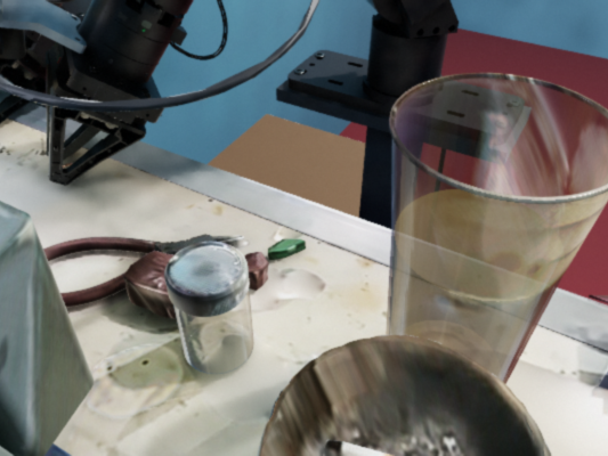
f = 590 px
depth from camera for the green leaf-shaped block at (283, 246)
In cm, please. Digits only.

38.9

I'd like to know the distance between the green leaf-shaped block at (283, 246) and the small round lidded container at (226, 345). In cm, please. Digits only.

10.0

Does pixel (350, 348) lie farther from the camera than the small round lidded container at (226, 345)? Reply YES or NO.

NO.

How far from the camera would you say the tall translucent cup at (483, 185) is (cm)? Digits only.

28.3

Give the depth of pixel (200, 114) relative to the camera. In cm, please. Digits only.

136.8

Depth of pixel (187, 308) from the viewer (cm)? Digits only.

28.6

